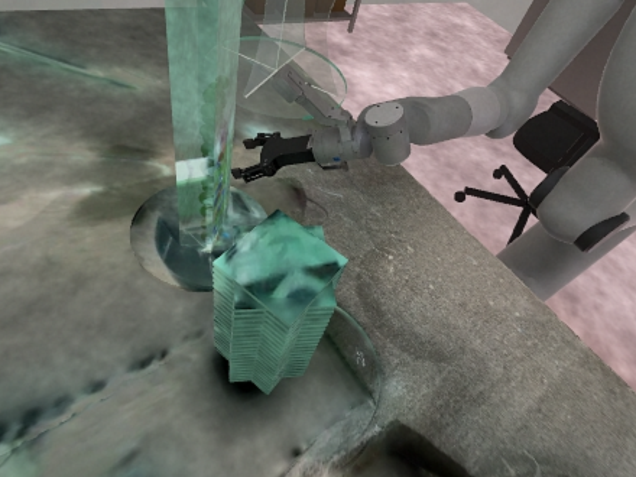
Operator: Give me the range from the camera to the tall green column at (174, 217).
a: 37.2 cm
b: 13.0 cm
c: 63.0 cm
d: 22.0 cm
Robot: c
Operator: Depth-wise, pixel (324, 312) or pixel (620, 75): which comes first?
a: pixel (620, 75)
b: pixel (324, 312)
Robot: b
Operator: what depth is pixel (281, 139) at
a: 121.2 cm
b: 70.8 cm
Robot: b
Operator: Pixel (243, 315) — depth?
a: 11.3 cm
b: 66.5 cm
c: 20.4 cm
d: 36.8 cm
Robot: d
Operator: So how far away from us is pixel (278, 272) in this picture?
a: 38.1 cm
b: 14.5 cm
c: 23.5 cm
Robot: a
